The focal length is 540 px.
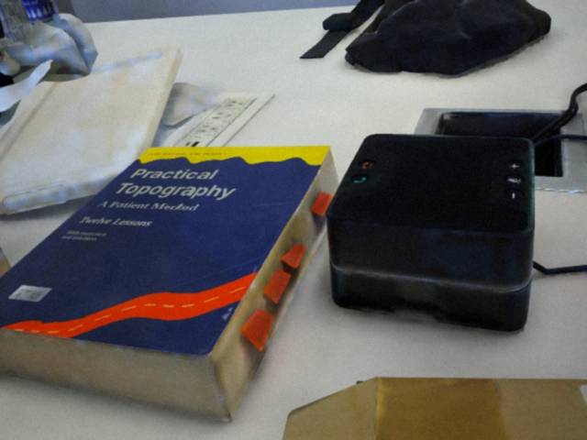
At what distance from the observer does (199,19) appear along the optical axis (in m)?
1.146

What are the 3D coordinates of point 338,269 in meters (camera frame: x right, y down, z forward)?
(0.029, 0.032, 0.341)

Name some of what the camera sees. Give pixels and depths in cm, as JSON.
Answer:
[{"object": "black cable", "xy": [578, 269], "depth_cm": 35.3}, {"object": "crumpled sheet", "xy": [64, 60], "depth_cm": 42.2}, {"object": "black pouch", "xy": [500, 23], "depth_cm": 68.4}, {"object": "blue book", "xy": [78, 310], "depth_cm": 32.2}]

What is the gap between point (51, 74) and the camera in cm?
41.5

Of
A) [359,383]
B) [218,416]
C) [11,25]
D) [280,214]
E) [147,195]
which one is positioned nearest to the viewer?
[359,383]

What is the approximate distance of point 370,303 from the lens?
34.4 centimetres

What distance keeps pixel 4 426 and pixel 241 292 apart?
0.160 meters

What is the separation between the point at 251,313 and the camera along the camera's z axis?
0.317 m

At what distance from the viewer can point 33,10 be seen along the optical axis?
114.5 cm

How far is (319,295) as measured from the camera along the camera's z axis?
372 mm

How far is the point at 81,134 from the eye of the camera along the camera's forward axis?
60.2cm

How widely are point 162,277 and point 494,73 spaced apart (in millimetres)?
514

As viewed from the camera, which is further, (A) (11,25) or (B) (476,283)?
(A) (11,25)

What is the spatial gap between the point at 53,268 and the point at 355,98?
42.1 cm

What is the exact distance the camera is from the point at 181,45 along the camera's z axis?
0.988m

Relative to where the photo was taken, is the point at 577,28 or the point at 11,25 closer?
the point at 577,28

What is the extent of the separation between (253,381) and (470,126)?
393mm

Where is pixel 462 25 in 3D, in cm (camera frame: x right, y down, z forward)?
(22.2, -25.6, 70.9)
